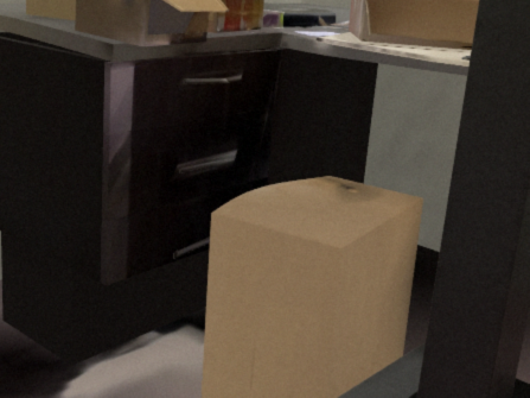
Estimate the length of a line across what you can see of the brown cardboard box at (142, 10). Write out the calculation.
Actual size ≈ 26.2 cm
Edge pixels: (76, 9), (213, 13)
Size in the image = √((213 − 76)² + (13 − 9)²) = 137 px
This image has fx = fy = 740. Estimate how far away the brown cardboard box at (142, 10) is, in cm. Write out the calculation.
Distance from the camera = focal length × actual size / size in the image = 740 × 26.2 / 137 = 141.5 cm
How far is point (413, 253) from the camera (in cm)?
156.1
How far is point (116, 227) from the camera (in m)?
1.440
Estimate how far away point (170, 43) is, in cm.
137.4
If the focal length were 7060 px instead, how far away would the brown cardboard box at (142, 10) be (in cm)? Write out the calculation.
Distance from the camera = focal length × actual size / size in the image = 7060 × 26.2 / 137 = 1350.2 cm
